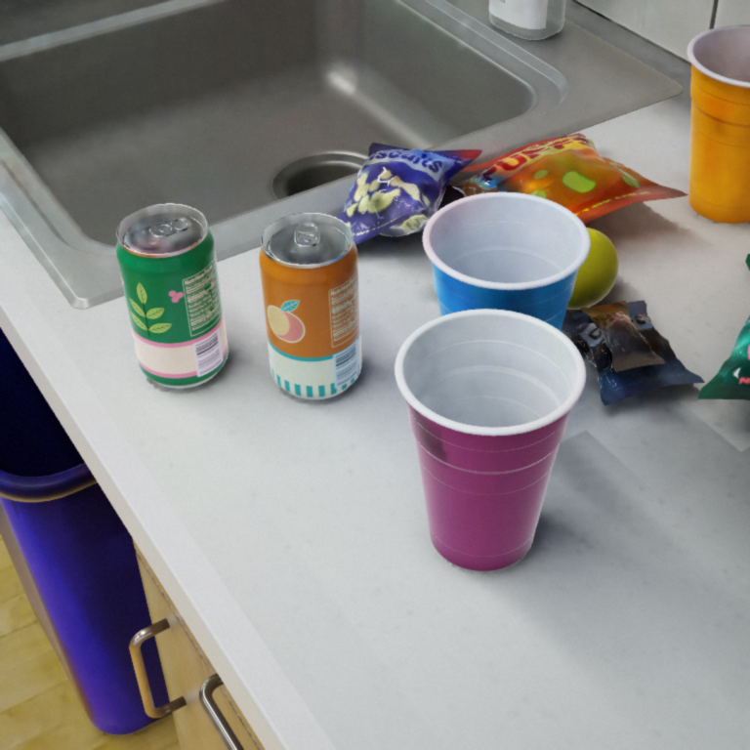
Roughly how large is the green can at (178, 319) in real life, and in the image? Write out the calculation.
Actual span: about 11.4 cm
Edge pixels: (156, 204), (192, 386)
Apparent span = sqrt((192 - 156)^2 + (386 - 204)^2) = 186 px
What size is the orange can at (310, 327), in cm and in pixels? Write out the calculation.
Actual span: about 11.3 cm
Edge pixels: (306, 213), (313, 399)
Apparent span = sqrt((313 - 306)^2 + (399 - 213)^2) = 186 px
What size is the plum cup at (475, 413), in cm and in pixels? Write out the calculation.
Actual span: about 13.2 cm
Edge pixels: (432, 544), (510, 311)
Apparent span = sqrt((510 - 432)^2 + (544 - 311)^2) = 246 px
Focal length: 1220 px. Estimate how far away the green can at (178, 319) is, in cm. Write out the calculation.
Depth = focal length * actual span / apparent span = 1220 * 11.4 / 186 = 74.8 cm
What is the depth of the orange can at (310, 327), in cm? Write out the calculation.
Depth = focal length * actual span / apparent span = 1220 * 11.3 / 186 = 74.1 cm
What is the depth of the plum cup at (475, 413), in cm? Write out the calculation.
Depth = focal length * actual span / apparent span = 1220 * 13.2 / 246 = 65.5 cm
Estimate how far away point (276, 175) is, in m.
1.202
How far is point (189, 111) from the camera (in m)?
1.248
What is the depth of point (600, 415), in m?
0.739
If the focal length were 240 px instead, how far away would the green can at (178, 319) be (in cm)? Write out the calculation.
Depth = focal length * actual span / apparent span = 240 * 11.4 / 186 = 14.7 cm
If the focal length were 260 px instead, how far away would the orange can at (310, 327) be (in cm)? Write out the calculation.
Depth = focal length * actual span / apparent span = 260 * 11.3 / 186 = 15.8 cm
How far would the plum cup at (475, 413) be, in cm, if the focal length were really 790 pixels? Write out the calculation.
Depth = focal length * actual span / apparent span = 790 * 13.2 / 246 = 42.4 cm
